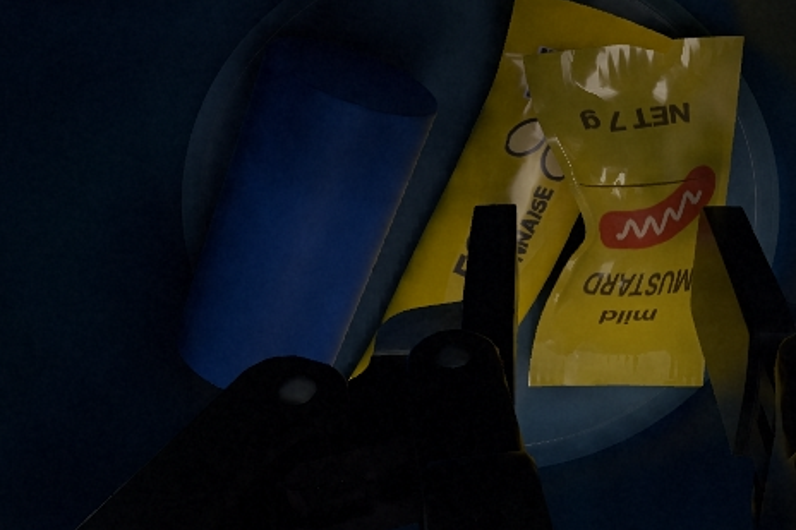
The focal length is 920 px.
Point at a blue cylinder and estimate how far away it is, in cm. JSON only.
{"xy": [333, 203], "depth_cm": 15.0}
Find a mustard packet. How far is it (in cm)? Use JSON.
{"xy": [604, 129], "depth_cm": 16.4}
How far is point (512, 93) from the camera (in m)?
0.16
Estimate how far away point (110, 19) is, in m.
0.13
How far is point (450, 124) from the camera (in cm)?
17.5
